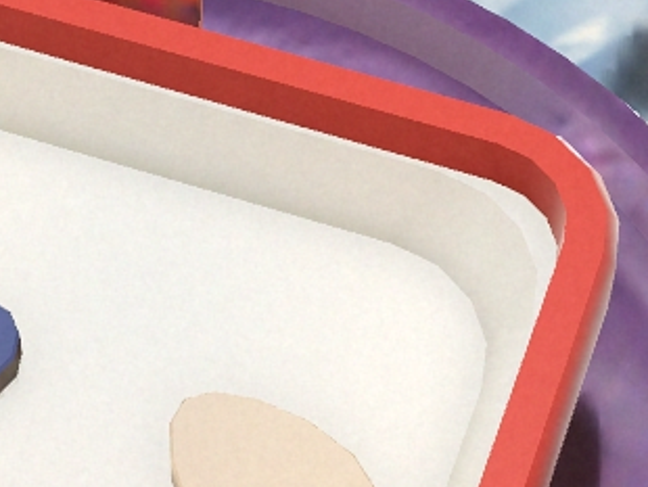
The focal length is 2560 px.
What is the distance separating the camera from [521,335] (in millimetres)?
256

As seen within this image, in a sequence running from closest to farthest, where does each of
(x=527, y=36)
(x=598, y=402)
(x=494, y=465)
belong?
(x=494, y=465)
(x=598, y=402)
(x=527, y=36)

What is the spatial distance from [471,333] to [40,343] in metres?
0.04

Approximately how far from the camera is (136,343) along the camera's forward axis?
0.26m

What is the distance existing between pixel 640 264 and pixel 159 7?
64 mm

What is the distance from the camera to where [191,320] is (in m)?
0.27

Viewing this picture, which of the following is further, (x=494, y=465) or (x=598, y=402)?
(x=598, y=402)

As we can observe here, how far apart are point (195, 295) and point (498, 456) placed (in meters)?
0.04

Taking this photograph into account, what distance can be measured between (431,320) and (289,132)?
2.5 cm

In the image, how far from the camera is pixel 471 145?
0.856 feet

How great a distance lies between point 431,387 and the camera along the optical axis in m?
0.26

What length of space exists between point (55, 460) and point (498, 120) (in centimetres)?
5.6

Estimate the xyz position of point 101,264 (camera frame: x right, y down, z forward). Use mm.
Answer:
(-23, 2, 269)

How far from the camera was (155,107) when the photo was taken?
0.27m

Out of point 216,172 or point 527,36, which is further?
point 527,36

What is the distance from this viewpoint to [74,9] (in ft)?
0.88

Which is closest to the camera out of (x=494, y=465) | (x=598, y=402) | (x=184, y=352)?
(x=494, y=465)

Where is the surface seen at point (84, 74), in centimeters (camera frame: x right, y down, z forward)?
(-2.5, -1.8, 27.2)

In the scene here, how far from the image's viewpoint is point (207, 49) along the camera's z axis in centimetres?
26.6

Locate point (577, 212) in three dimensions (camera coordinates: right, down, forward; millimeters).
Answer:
(25, -3, 255)

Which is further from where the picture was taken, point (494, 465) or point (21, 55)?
point (21, 55)

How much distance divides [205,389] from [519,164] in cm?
3.9

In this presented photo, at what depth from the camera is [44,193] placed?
0.900 feet
